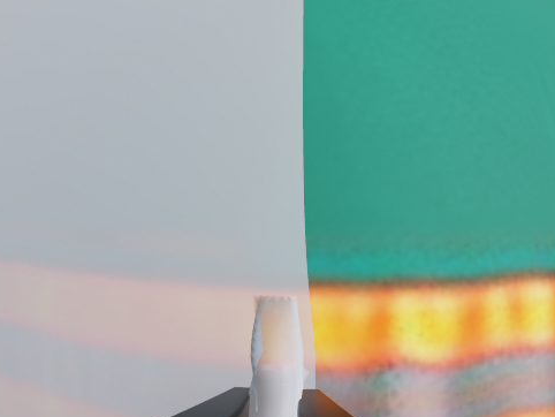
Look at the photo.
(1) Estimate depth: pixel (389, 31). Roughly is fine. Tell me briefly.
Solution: The depth is 0.09 meters.
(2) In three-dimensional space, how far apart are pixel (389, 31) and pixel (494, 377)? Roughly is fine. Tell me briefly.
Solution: Just about 0.09 meters.
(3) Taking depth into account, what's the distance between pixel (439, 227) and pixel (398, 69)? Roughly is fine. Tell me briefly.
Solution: Approximately 0.04 meters.
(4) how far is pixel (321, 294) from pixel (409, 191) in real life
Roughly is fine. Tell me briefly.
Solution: roughly 0.03 meters
